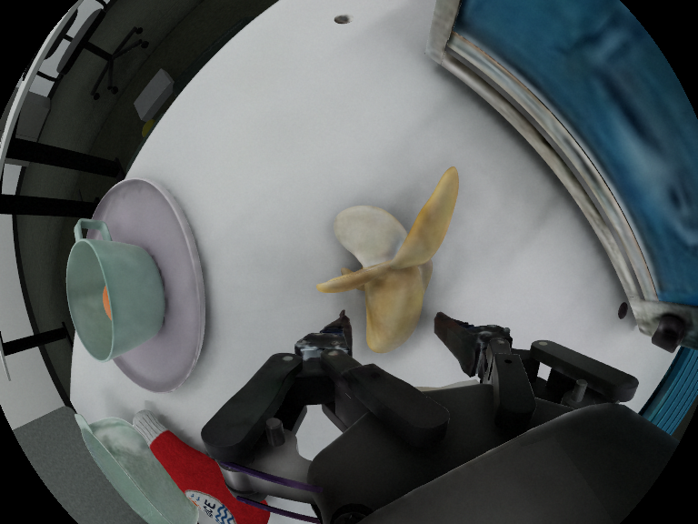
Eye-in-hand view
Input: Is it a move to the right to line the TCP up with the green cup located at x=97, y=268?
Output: no
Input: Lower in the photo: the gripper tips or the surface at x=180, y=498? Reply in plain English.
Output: In the photo, the surface at x=180, y=498 appears lower than the gripper tips.
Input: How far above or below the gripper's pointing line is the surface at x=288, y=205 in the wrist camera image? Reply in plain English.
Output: Should be 9.0 centimetres up.
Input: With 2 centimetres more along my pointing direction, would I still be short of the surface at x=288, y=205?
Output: yes
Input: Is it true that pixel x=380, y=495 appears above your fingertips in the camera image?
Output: No.
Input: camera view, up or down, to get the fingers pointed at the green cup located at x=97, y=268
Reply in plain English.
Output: Up in the wrist-cam view.
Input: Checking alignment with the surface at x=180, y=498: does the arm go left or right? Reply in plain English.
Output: Left, I think.
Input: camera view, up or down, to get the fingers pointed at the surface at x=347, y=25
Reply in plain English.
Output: That's a move up.
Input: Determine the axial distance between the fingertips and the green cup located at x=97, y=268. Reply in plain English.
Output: Approx. 2.6 centimetres.
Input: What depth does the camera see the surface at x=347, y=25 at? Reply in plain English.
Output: That's 19.4 centimetres.
